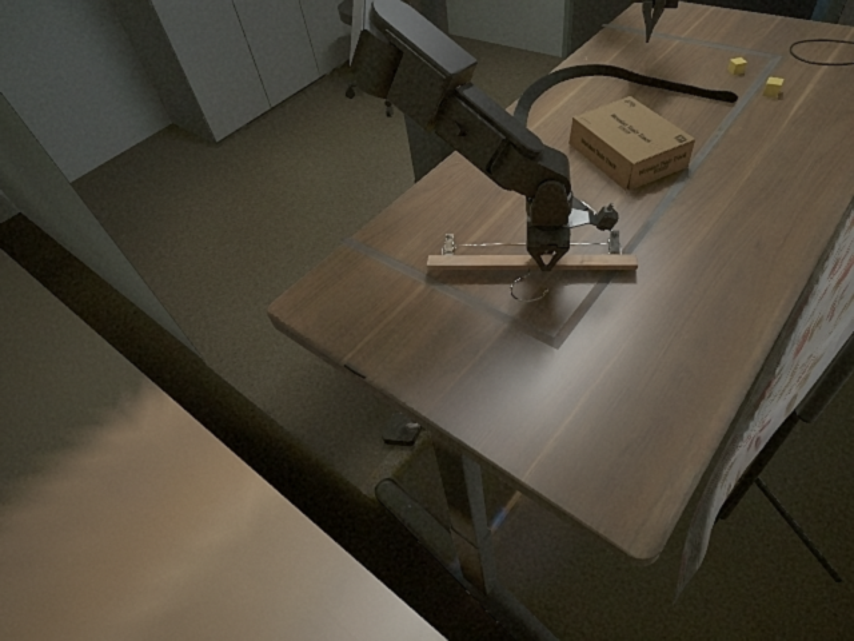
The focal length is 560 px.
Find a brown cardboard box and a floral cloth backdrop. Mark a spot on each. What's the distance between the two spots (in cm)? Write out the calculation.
Brown cardboard box: pixel (635, 136), depth ~ 109.5 cm
Floral cloth backdrop: pixel (819, 318), depth ~ 67.3 cm
Gap in the image plane ~ 36.3 cm
Depth gap = 109.5 - 67.3 = 42.2 cm
Straight-line distance = sqrt(gap in the image plane**2 + depth gap**2) = sqrt(36.3**2 + 42.2**2) = 55.7 cm
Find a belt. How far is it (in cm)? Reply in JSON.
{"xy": [586, 68], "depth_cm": 138.5}
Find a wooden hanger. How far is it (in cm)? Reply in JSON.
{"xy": [434, 261], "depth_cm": 99.1}
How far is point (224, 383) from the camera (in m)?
2.02
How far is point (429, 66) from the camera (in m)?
0.76
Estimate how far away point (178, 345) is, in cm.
217.3
